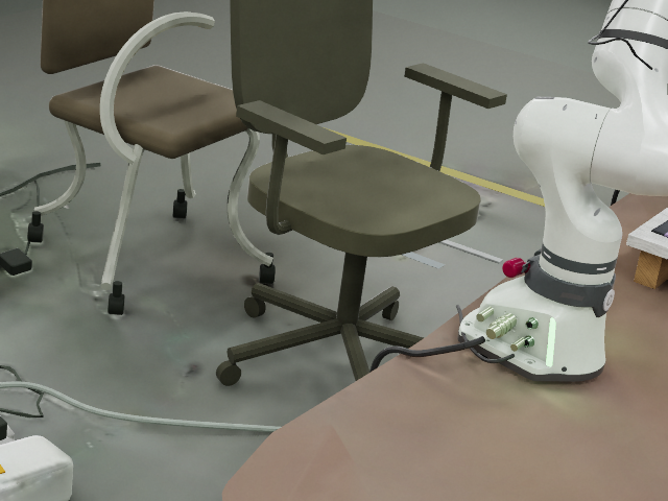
Operator: In terms of depth, which comes first from the camera: the spot at pixel (140, 482) or the brown chair seen at (166, 97)? Return JSON.
Robot: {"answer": "spot at pixel (140, 482)"}
Operator: Give the depth of the spot at pixel (294, 259) relative to the camera. Use meters. Return JSON.
Robot: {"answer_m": 4.14}
Operator: Looking at this photo, what's the depth of the office chair seen at (358, 189) (meters)? Return JSON.
Robot: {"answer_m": 3.40}
Operator: Compared to the spot at pixel (545, 423), how much farther from the lens is the spot at pixel (281, 268) (meters)? Return JSON.
Robot: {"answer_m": 2.03}
Operator: How much distance separates the camera from the spot at pixel (214, 421) (meters)? Return JSON.
Robot: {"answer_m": 3.31}
